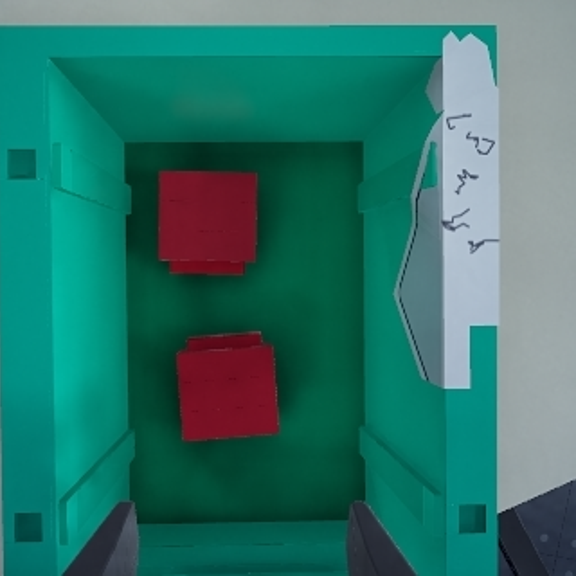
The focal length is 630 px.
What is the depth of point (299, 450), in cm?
22.6
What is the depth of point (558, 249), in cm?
22.9
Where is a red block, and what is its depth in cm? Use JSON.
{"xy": [207, 211], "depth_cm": 20.6}
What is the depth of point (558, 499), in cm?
102.4
